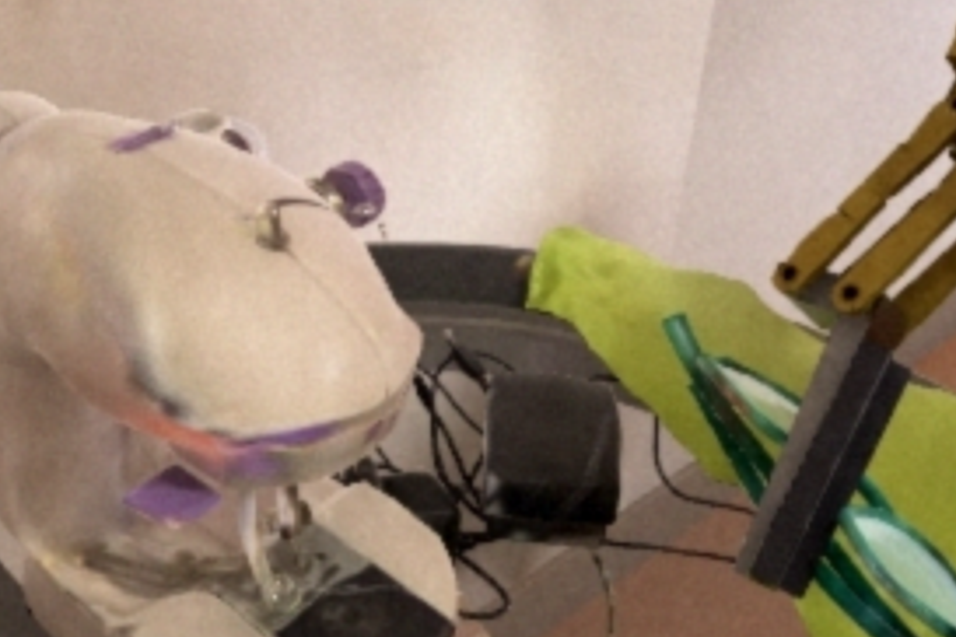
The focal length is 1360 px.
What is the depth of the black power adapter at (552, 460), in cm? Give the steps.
True span ≈ 5.0 cm
Edges: (483, 456), (619, 464)
Span in pixels = sqrt((619 - 483)^2 + (464 - 456)^2) = 136 px
Distance from the camera = focal length * true span / span in pixels = 1360 * 5.0 / 136 = 50.0 cm
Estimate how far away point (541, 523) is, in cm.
50.8
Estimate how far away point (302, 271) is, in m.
0.33
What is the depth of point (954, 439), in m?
0.57
